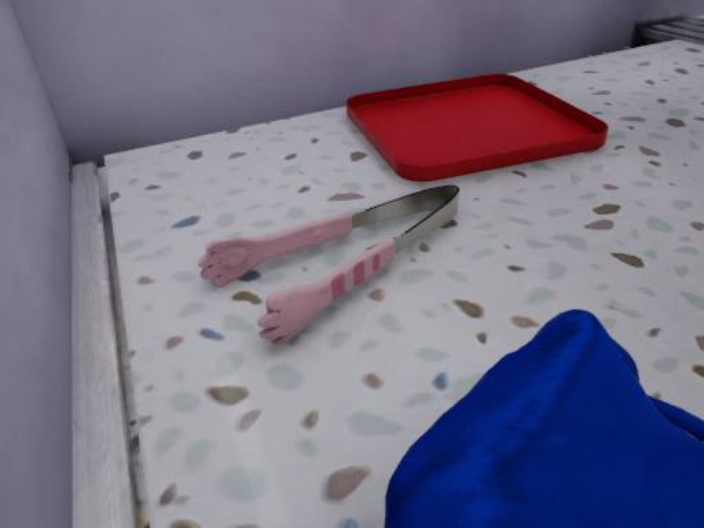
distance from camera to pixel (84, 294), in cm? Reply in plain English.
I'd say 36.8 centimetres.
From the viewpoint of this shot, is pixel (235, 481) under 40 centimetres away? Yes or no?
yes
Pixel (235, 481) and the red box lid near (421, 146): distance, in cm? Reply in plain English.
I get 33.8 centimetres.
Need depth of pixel (506, 338) from the camera. Give it in cm. Reply in plain English.
I'd say 28.3 centimetres.
Measure how far pixel (506, 338) and pixel (63, 398) are from each other. Give it in cm. Reply in plain English.
Close to 22.3 centimetres.
